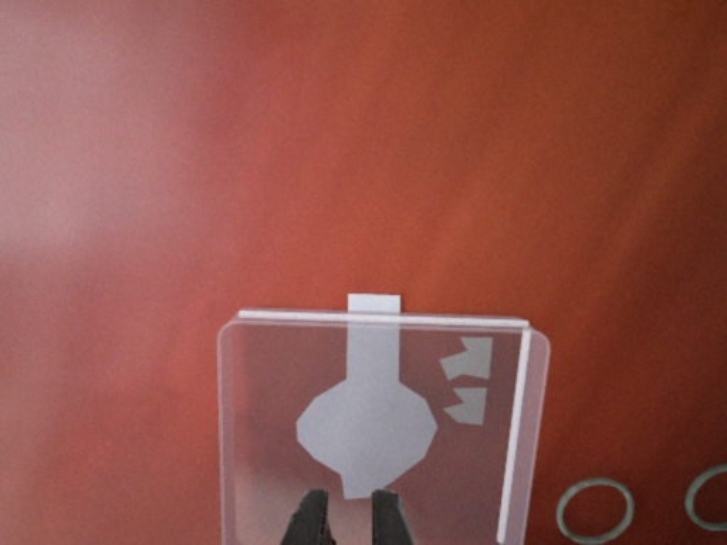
* **pixel (361,308) alignment move from the tool axis:** 0 cm to the right and 3 cm up
* **pixel (362,303) alignment move from the tool axis:** 0 cm to the right and 4 cm up
* **pixel (362,303) camera depth:** 10 cm
* **fingertips to pixel (722,464) along approach axis:** 2 cm
* **the pale grey-green rubber band at pixel (594,480) side-to-side offset from the jaws:** 6 cm to the right
* **pixel (722,464) left or right of hand:** right
